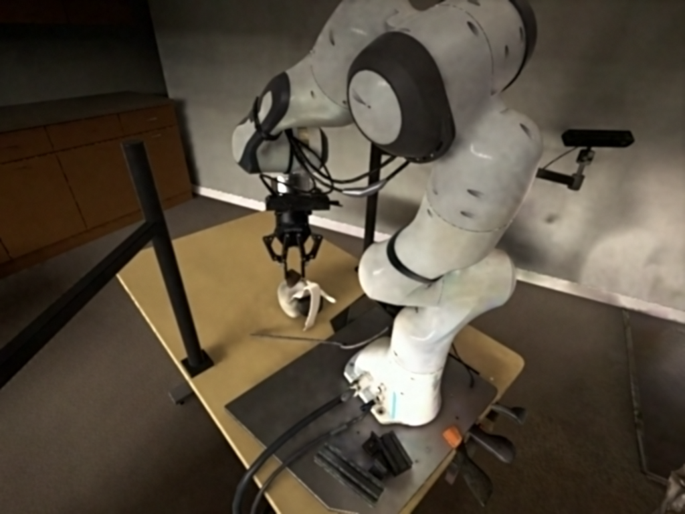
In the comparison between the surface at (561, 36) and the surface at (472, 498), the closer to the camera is the surface at (472, 498).
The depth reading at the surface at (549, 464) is 1.42 m.
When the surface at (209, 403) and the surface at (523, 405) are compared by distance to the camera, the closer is the surface at (209, 403).
